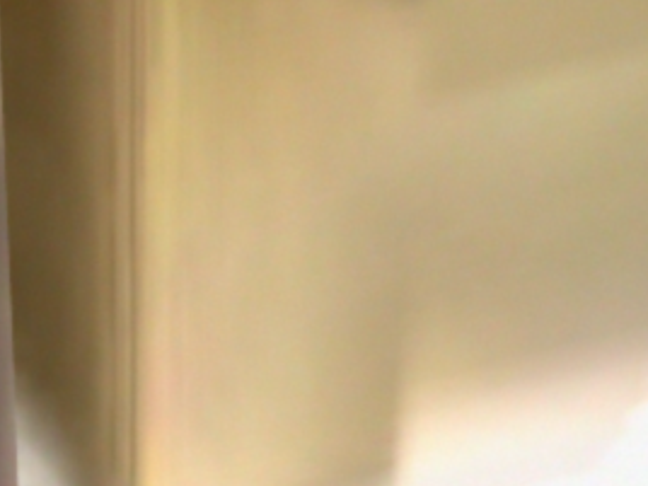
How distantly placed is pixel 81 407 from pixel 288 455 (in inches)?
1.00

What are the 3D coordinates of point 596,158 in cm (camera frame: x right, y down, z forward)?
(3.2, -1.0, 67.6)

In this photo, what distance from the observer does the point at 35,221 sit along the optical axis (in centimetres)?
68.2

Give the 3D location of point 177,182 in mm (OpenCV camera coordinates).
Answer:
(-16, -7, 650)

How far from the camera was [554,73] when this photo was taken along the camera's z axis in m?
0.667

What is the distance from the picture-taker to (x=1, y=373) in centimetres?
65.6

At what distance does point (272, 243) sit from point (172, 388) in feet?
0.067

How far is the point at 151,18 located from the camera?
639 millimetres

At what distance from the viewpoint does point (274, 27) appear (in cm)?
64.6

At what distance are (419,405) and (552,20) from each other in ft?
0.164

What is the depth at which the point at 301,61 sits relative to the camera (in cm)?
65.0

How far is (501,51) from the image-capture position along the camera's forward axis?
662 mm

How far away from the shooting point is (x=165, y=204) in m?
0.651

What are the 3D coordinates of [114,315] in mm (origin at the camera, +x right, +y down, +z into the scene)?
(-24, 8, 665)

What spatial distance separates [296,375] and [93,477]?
2.9 cm

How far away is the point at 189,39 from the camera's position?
0.641 meters
